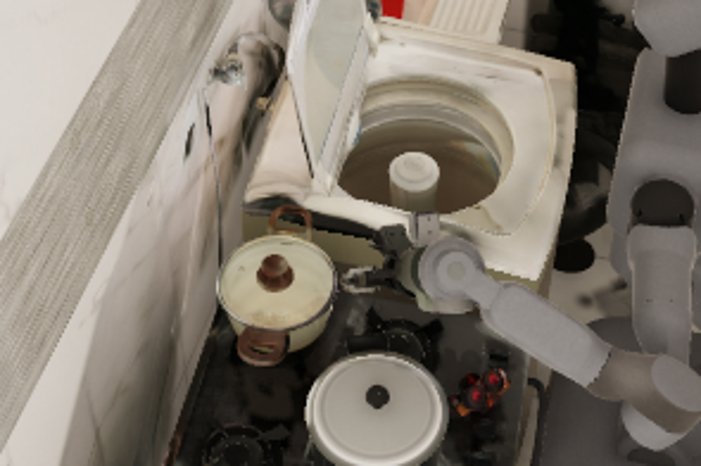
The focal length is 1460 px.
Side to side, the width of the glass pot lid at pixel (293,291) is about 0.20 m.
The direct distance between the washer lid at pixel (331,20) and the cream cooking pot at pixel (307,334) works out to 0.59 m.
